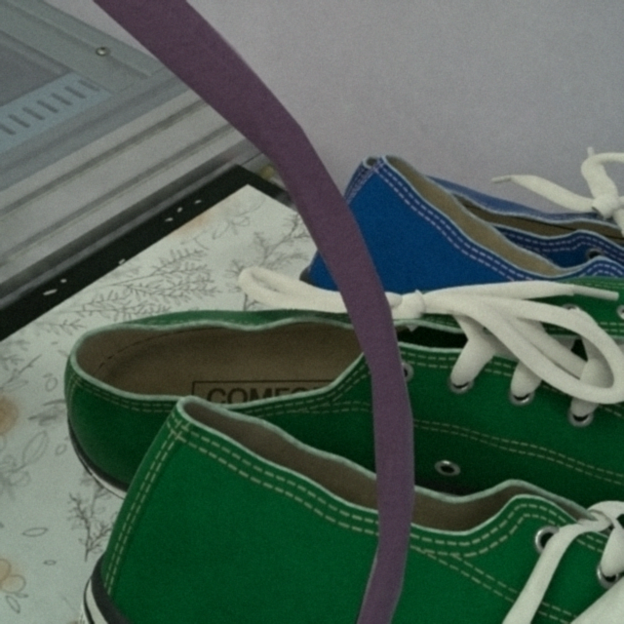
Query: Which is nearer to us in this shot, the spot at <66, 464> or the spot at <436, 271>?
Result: the spot at <436, 271>
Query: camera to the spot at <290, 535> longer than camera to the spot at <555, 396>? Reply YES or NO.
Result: NO
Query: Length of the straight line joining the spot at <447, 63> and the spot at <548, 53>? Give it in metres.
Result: 0.064 m
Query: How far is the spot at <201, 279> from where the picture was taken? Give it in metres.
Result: 0.682 m
